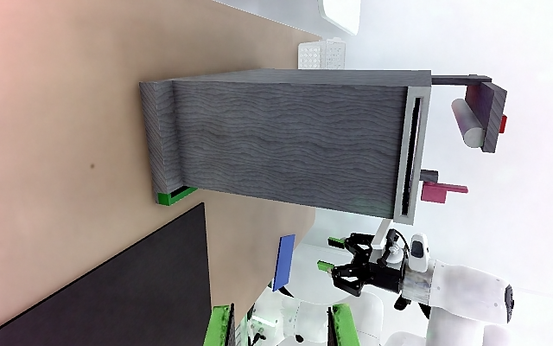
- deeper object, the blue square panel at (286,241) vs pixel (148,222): blue square panel at (286,241)
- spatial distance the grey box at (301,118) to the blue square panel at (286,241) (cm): 60.9
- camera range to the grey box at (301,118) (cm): 35.4
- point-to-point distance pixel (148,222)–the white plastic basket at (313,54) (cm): 57.4
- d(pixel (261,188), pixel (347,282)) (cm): 38.7
